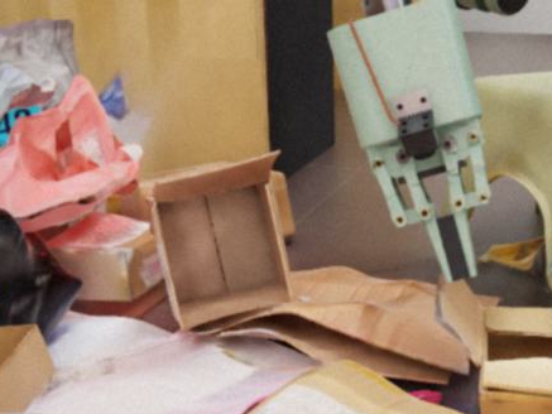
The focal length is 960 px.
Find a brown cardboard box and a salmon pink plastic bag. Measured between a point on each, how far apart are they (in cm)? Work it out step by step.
Brown cardboard box: at (192, 263), depth ≈ 107.6 cm
Salmon pink plastic bag: at (43, 147), depth ≈ 113.3 cm
Offset across the image ≈ 23.1 cm
Depth offset = 113.3 - 107.6 = 5.7 cm
Distance = √(offset across the image² + depth offset²) = √(23.1² + 5.7²) = 23.8 cm
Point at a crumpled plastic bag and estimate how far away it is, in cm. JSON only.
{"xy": [8, 87], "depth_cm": 105.1}
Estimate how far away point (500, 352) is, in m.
0.863
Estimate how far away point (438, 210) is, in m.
1.536
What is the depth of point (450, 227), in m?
0.728
